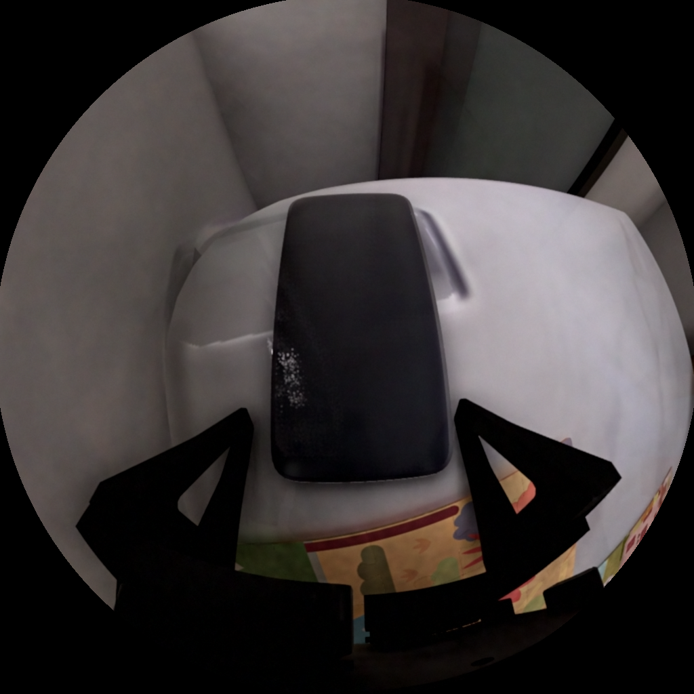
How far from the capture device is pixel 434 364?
0.108 meters

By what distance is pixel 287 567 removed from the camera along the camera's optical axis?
0.286 feet

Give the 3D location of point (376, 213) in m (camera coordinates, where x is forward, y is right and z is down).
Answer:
(0.137, 0.019, -0.084)

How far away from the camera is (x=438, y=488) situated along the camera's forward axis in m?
0.101

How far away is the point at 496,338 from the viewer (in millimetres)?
123

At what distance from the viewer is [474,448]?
89 mm

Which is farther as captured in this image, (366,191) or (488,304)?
(366,191)

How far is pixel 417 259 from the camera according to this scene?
0.125 meters

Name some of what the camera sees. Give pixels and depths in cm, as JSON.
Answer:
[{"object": "black phone", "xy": [327, 407], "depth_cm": 10.4}]

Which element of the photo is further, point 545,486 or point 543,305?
point 543,305

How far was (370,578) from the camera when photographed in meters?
0.085

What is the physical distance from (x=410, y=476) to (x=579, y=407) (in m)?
0.130

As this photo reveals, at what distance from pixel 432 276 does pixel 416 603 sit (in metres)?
0.157

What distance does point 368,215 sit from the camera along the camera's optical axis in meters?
0.137

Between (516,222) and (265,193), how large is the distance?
559mm

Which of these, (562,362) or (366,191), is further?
(366,191)

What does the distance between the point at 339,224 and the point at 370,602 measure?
179mm

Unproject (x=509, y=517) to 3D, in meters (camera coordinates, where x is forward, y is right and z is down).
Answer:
(0.067, 0.067, 0.070)
